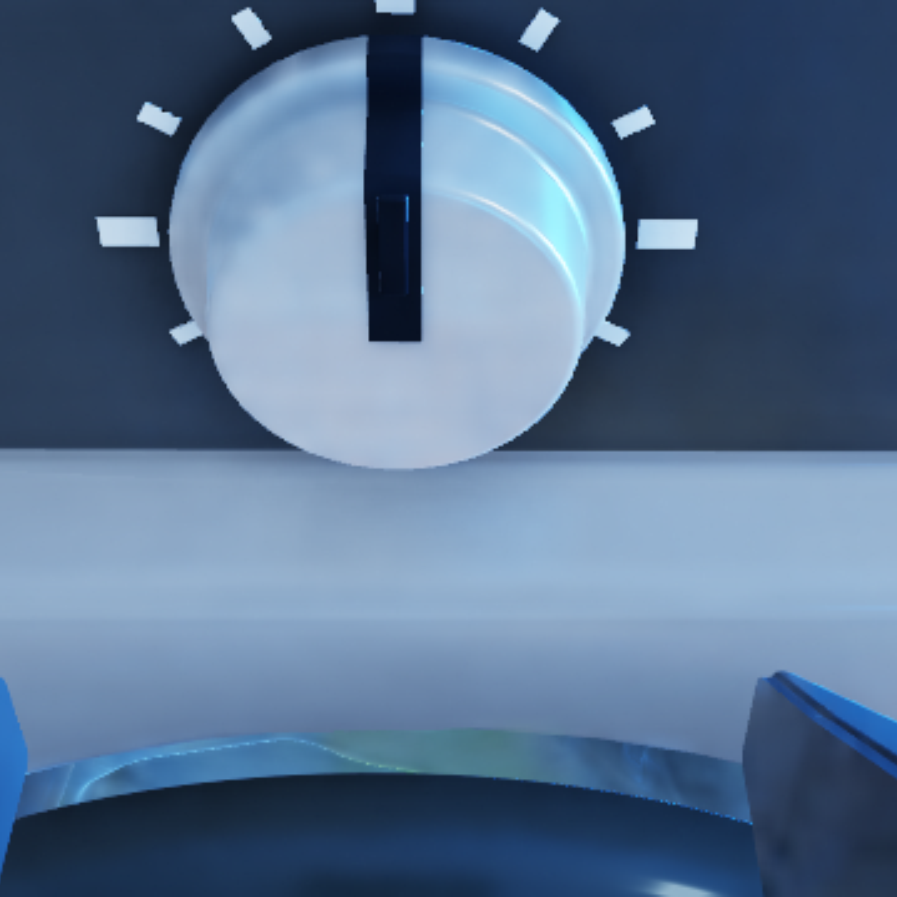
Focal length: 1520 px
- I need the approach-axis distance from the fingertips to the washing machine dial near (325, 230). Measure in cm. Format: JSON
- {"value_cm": 4.4}
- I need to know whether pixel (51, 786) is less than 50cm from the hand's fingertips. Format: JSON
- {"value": true}
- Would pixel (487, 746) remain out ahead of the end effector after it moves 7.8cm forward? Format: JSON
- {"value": true}
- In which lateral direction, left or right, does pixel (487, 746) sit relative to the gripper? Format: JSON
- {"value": "right"}
